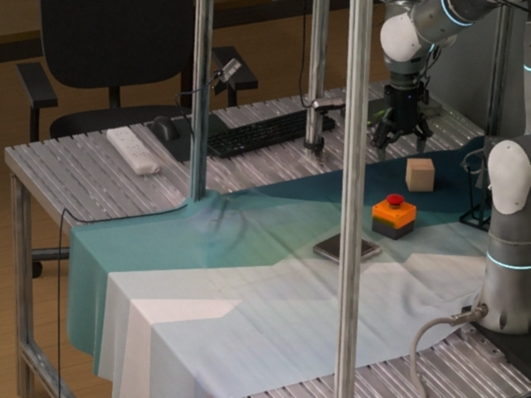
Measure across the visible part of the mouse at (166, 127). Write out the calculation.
Real size ~ 5.3 cm
Opposite edges: (158, 136), (173, 122)
Apparent size = sqrt((173 - 158)**2 + (136 - 122)**2) = 21 px
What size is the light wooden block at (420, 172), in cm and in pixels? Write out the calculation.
Real size ~ 8.2 cm
Opposite edges: (420, 159), (420, 191)
Apparent size = 191 - 159 = 32 px
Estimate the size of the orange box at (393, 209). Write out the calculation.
Real size ~ 10.8 cm
Opposite edges: (392, 239), (395, 194)
Apparent size = sqrt((395 - 392)**2 + (239 - 194)**2) = 45 px
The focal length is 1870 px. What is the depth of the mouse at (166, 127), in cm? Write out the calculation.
Distance = focal length * real size / apparent size = 1870 * 5.3 / 21 = 472.0 cm
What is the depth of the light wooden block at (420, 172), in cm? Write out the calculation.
Distance = focal length * real size / apparent size = 1870 * 8.2 / 32 = 479.2 cm
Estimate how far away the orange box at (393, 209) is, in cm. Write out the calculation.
Distance = focal length * real size / apparent size = 1870 * 10.8 / 45 = 448.8 cm
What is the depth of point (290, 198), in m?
4.59
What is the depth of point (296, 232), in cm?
443.8
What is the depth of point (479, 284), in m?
4.25
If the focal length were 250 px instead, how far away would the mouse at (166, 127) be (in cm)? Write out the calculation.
Distance = focal length * real size / apparent size = 250 * 5.3 / 21 = 63.1 cm
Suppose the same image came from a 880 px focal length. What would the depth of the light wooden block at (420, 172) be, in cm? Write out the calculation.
Distance = focal length * real size / apparent size = 880 * 8.2 / 32 = 225.5 cm
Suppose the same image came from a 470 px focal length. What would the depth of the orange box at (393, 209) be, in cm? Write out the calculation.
Distance = focal length * real size / apparent size = 470 * 10.8 / 45 = 112.8 cm
